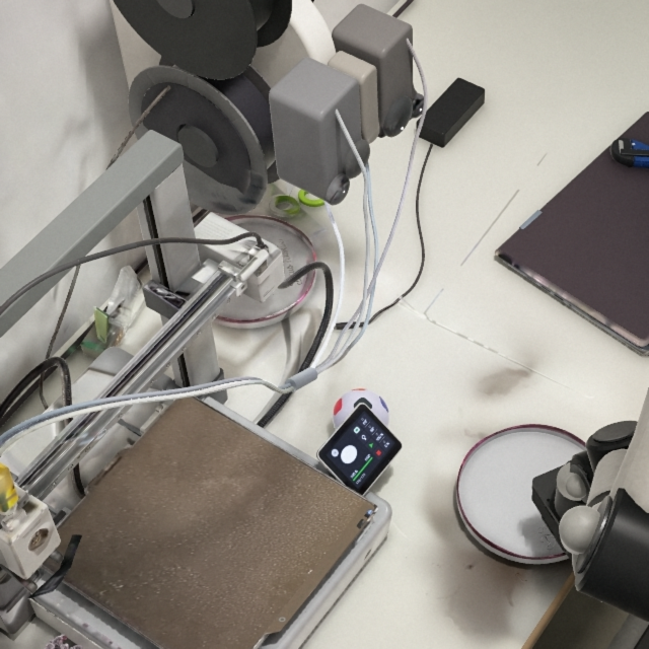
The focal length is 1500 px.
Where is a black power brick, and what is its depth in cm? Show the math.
Location: (456, 106)
Endpoints: (437, 99), (464, 124)
Size in the image = √((464 - 437)² + (124 - 99)²) = 37 px
Actual size ≈ 5.1 cm
Distance from the camera = focal length · actual size / size in the image = 1500 · 5.1 / 37 = 206.8 cm
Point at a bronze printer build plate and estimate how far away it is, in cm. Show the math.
Location: (218, 578)
Endpoints: (139, 632), (270, 441)
Size in the image = √((270 - 139)² + (632 - 441)²) = 232 px
Actual size ≈ 26.1 cm
Distance from the camera = focal length · actual size / size in the image = 1500 · 26.1 / 232 = 168.8 cm
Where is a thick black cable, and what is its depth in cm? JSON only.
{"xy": [313, 264], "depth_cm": 174.1}
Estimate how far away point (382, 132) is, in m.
1.55
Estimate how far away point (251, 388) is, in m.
1.82
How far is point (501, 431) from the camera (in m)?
1.73
